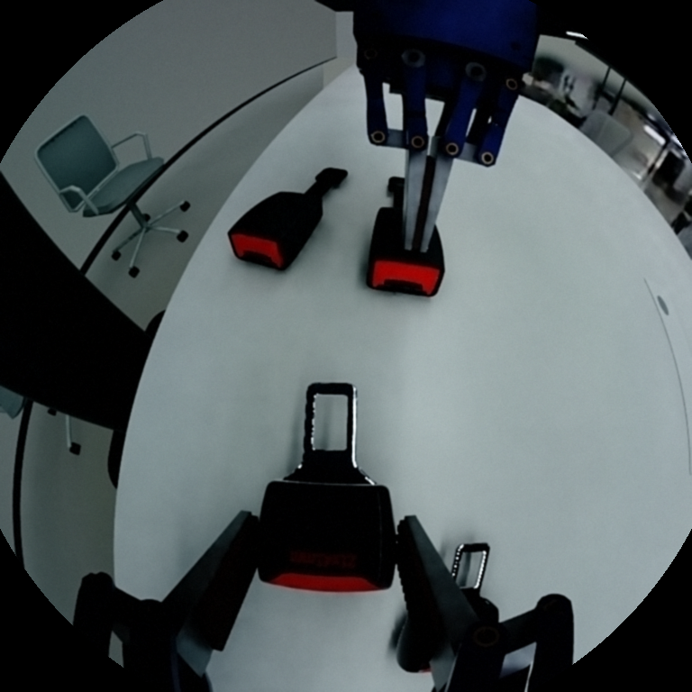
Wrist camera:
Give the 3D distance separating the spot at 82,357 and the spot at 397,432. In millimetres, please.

It comes to 291 millimetres.

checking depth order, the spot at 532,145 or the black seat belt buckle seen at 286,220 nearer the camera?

The black seat belt buckle seen at 286,220 is closer to the camera.

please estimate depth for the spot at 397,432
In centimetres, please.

Its depth is about 14.6 centimetres.

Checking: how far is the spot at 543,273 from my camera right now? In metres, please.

0.201 metres.

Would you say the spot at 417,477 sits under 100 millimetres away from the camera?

No

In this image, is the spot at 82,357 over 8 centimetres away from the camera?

Yes

